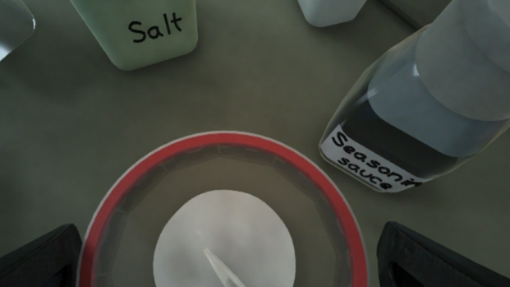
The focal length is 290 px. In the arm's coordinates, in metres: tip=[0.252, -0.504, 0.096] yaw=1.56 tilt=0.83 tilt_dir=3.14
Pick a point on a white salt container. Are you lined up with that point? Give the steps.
White salt container: pixel (132, 16)
Spot straight below the gripper: (229, 245)
Offset right in the picture ≈ -0.052 m
Offset up in the picture ≈ 0.120 m
Picture right, in the arm's axes = (cos(yaw), sin(yaw)) = (cos(1.56), sin(1.56)) = (0.011, 1.000)
Picture up, in the arm's axes = (-sin(yaw), cos(yaw)) = (-1.000, 0.011)
Move = offset right · picture right + offset up · picture up = -0.052 · (0.011, 1.000) + 0.120 · (-1.000, 0.011) = (-0.121, -0.051) m
Target = tip + move = (0.252, -0.504) + (-0.121, -0.051) = (0.131, -0.555) m
Distance to move = √((-0.121)² + (-0.051)²) = 0.131 m
Lined up (within 0.02 m)? 0.131 ≥ 0.02, so no
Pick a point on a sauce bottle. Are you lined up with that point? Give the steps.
Sauce bottle: pixel (388, 155)
Spot straight below the gripper: (229, 245)
Offset right in the picture ≈ 0.077 m
Offset up in the picture ≈ 0.041 m
Picture right, in the arm's axes = (cos(yaw), sin(yaw)) = (cos(1.56), sin(1.56)) = (0.011, 1.000)
Picture up, in the arm's axes = (-sin(yaw), cos(yaw)) = (-1.000, 0.011)
Move = offset right · picture right + offset up · picture up = 0.077 · (0.011, 1.000) + 0.041 · (-1.000, 0.011) = (-0.040, 0.077) m
Target = tip + move = (0.252, -0.504) + (-0.040, 0.077) = (0.212, -0.427) m
Distance to move = √((-0.040)² + 0.077²) = 0.087 m
Lined up (within 0.02 m)? 0.087 ≥ 0.02, so no
